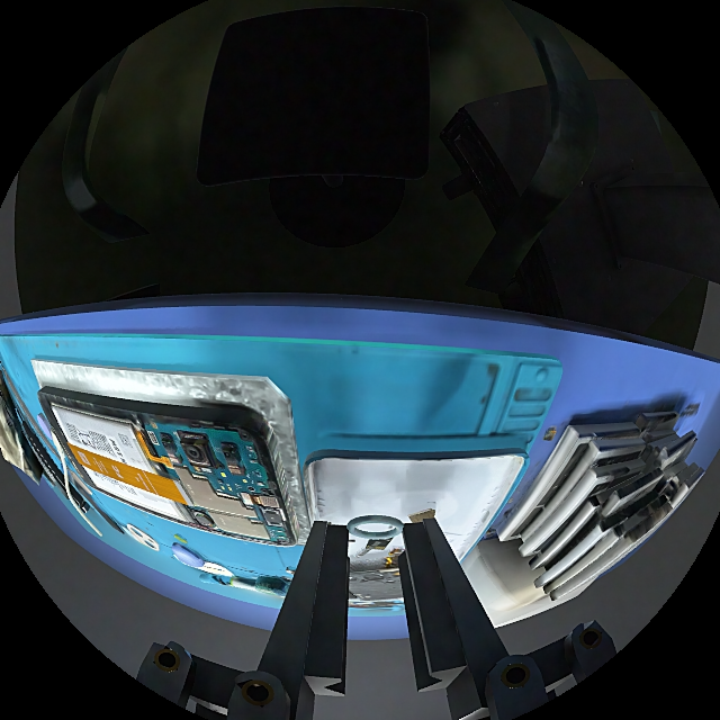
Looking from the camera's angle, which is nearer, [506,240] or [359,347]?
[359,347]

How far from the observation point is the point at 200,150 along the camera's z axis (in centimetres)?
25.6

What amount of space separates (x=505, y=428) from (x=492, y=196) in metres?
0.483

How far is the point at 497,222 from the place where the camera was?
426 mm

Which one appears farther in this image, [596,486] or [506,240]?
[506,240]

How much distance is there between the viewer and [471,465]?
8.6 centimetres

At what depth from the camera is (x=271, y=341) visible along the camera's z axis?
0.228ft

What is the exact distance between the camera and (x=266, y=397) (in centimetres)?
7.2

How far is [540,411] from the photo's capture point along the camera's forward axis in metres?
0.079

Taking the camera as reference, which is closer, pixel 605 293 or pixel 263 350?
pixel 263 350

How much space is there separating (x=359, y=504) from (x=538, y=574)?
5.08 inches

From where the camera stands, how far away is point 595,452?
0.074 m

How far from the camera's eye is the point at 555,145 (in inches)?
5.46

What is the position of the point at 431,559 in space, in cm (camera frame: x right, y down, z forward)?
(2.1, 5.9, 6.2)

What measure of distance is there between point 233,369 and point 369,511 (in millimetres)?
75

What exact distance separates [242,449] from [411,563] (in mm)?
60

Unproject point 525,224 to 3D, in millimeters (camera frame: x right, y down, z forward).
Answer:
(183, -149, 231)
